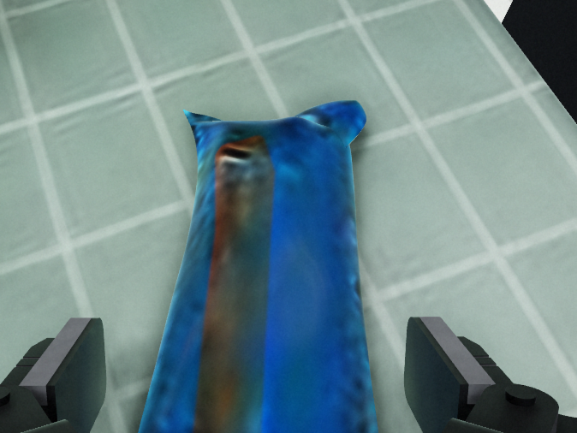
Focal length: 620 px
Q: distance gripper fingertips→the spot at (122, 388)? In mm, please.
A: approximately 40 millimetres
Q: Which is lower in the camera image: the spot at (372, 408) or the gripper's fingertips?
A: the spot at (372, 408)
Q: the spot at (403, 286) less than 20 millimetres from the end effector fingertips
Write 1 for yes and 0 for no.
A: 0
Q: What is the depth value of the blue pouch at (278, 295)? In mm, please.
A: approximately 157 millimetres
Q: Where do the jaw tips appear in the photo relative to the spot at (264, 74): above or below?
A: below
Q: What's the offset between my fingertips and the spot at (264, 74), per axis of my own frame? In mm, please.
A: right: 4 millimetres, up: 67 millimetres, forward: 76 millimetres
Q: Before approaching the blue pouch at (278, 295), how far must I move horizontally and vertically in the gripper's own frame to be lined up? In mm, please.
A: right: 6 millimetres, up: 12 millimetres
